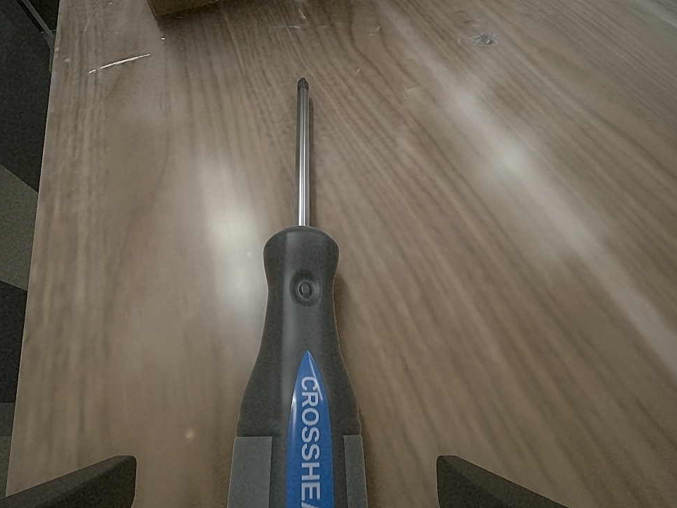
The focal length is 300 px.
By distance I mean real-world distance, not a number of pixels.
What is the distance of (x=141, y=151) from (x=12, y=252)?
1394 millimetres

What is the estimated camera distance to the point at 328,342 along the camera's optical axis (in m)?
0.083

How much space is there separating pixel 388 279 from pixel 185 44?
19.4 centimetres

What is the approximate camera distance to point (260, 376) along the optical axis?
76 mm

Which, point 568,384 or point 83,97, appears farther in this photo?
point 83,97

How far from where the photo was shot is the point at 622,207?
0.482 ft

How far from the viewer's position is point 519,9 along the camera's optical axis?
22.2 cm

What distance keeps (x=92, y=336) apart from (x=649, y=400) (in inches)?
7.59

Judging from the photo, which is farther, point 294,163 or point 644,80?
point 644,80

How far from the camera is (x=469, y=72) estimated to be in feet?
0.609

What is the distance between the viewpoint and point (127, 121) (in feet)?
0.490

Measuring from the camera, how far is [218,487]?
86mm

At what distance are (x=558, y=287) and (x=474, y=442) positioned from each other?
0.068 m

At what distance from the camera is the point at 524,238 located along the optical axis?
0.135 meters

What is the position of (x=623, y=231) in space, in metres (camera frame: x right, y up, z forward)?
(0.120, 0.010, 0.141)

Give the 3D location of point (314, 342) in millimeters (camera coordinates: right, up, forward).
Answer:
(-7, -24, 81)

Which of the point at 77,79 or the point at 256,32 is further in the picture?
the point at 256,32

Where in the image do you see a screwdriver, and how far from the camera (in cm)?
[295,400], 6.9 cm
